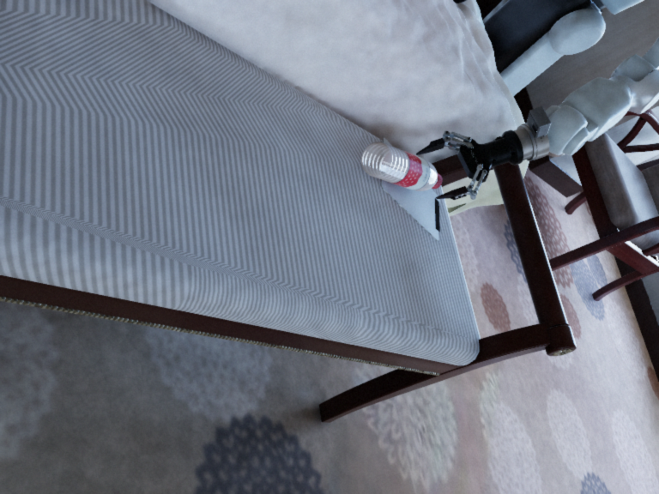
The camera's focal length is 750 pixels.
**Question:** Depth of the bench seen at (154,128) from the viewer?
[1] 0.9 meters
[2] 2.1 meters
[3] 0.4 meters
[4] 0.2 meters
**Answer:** [1]

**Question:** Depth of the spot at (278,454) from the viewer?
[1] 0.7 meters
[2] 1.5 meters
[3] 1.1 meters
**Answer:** [2]

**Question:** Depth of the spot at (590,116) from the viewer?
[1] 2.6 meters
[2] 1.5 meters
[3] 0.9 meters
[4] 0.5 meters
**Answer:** [2]

